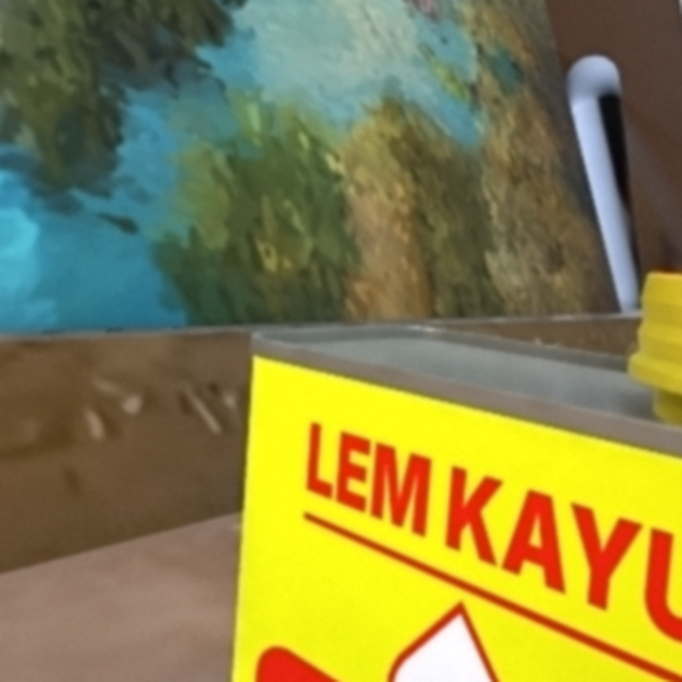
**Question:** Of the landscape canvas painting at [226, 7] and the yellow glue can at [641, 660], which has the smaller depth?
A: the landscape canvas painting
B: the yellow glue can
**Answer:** B: the yellow glue can

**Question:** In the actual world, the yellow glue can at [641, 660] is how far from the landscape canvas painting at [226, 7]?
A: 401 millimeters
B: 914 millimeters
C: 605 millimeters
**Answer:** A: 401 millimeters

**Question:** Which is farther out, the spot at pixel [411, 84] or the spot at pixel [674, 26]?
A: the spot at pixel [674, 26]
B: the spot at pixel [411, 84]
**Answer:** A: the spot at pixel [674, 26]

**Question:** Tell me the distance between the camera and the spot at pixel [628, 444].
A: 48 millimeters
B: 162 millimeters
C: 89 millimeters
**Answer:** C: 89 millimeters

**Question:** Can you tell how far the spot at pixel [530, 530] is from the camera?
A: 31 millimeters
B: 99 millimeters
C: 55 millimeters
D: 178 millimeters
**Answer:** B: 99 millimeters

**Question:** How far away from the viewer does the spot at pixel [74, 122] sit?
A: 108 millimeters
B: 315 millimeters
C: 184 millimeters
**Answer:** B: 315 millimeters

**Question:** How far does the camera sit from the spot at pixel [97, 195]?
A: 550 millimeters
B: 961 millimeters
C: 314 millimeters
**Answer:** C: 314 millimeters

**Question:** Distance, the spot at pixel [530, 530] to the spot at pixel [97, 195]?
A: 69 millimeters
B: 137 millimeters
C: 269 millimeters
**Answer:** C: 269 millimeters

